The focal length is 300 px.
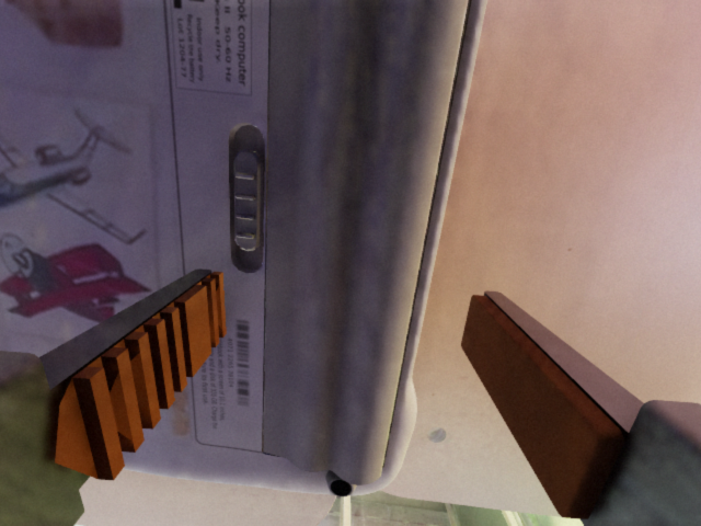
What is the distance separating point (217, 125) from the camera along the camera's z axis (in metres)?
0.086

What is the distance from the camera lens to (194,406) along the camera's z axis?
117mm

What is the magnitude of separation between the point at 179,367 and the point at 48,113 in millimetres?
93

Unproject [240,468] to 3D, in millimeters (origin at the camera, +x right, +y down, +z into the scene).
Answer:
(-46, 87, 126)

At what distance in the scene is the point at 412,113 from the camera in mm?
74

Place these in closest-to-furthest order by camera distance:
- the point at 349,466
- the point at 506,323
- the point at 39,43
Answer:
the point at 506,323 → the point at 39,43 → the point at 349,466

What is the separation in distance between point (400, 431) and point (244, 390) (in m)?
0.062

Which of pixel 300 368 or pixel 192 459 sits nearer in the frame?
pixel 300 368

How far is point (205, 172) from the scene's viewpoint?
0.295 feet

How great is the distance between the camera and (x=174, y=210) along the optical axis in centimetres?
9.4

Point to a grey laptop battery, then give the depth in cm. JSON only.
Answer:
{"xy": [331, 243], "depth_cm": 8.9}

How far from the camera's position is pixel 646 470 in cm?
3.1

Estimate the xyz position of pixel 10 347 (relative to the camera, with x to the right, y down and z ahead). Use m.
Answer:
(-0.133, 0.033, 0.117)

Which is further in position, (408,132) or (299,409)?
(299,409)

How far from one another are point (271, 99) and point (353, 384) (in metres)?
0.091

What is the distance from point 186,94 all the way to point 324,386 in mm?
100

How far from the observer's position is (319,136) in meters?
0.081

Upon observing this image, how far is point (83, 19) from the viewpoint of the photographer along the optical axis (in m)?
0.080
